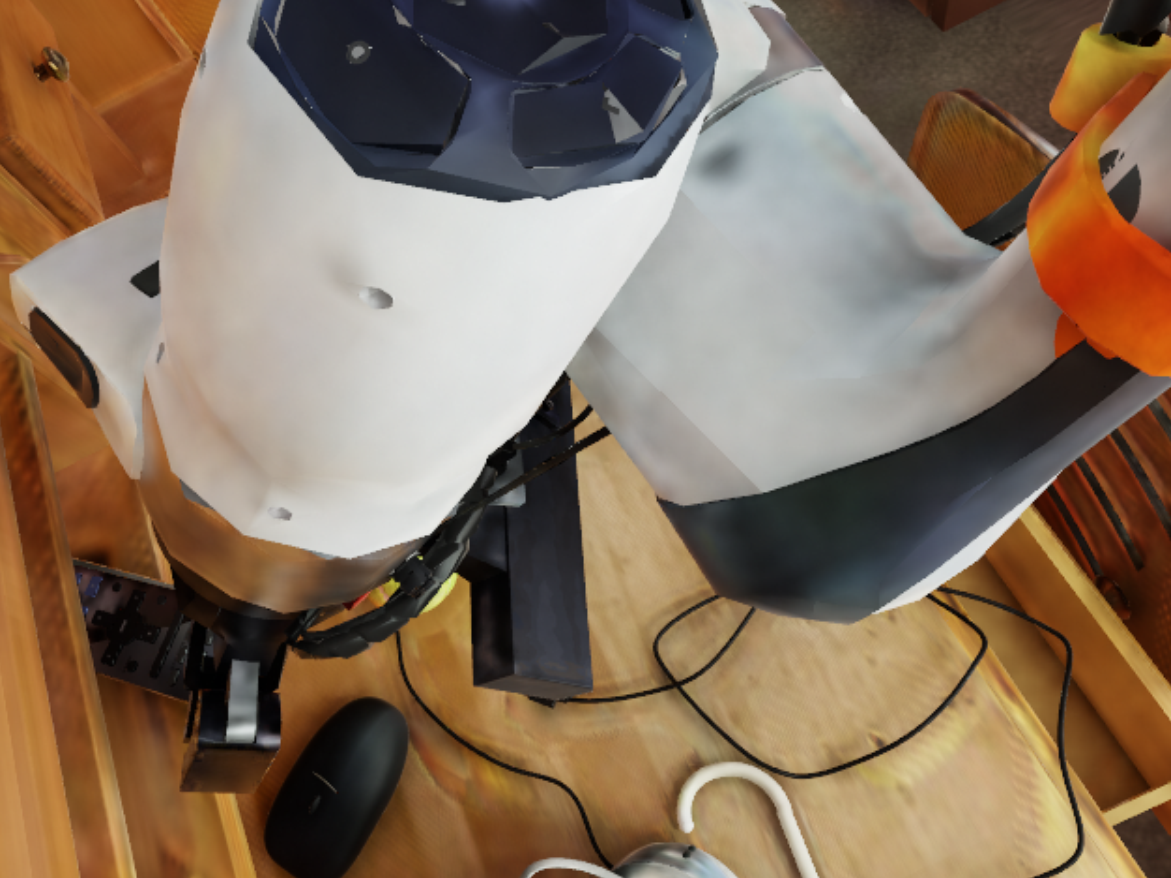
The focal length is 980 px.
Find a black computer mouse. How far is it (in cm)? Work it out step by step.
Location: (313, 826)
Endpoints: (288, 873), (389, 702)
Span in the image = √((389 − 288)² + (873 − 702)²) = 199 px
True span ≈ 10.9 cm
Distance = focal length × true span ÷ span in the image = 980 × 10.9 ÷ 199 = 53.7 cm
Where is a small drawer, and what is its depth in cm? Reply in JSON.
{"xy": [6, 90], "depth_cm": 54.7}
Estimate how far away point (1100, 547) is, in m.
0.625
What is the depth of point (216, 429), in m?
0.210
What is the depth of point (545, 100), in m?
0.140
